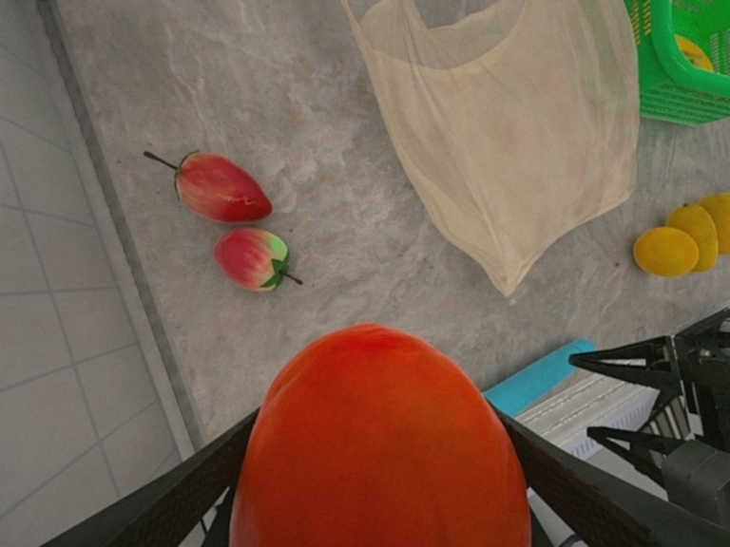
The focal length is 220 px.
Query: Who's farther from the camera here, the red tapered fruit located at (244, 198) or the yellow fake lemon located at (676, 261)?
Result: the yellow fake lemon
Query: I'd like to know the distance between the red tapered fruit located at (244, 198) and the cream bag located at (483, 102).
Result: about 24.2cm
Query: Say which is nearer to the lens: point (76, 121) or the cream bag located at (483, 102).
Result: the cream bag located at (483, 102)
